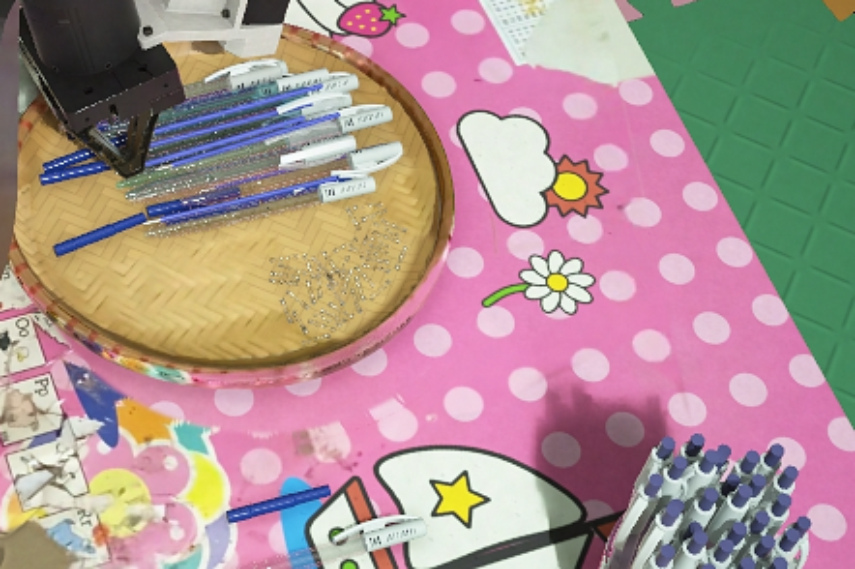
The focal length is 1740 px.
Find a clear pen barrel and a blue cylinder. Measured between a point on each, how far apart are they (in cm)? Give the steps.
Clear pen barrel: at (293, 155), depth ~ 103.9 cm
Blue cylinder: at (62, 250), depth ~ 100.0 cm
Gap across the image ~ 14.2 cm
Depth gap = 103.9 - 100.0 = 3.9 cm
Distance = sqrt(gap across the image**2 + depth gap**2) = sqrt(14.2**2 + 3.9**2) = 14.7 cm
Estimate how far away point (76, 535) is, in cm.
90.5
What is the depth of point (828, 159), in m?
1.486
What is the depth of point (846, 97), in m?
1.530
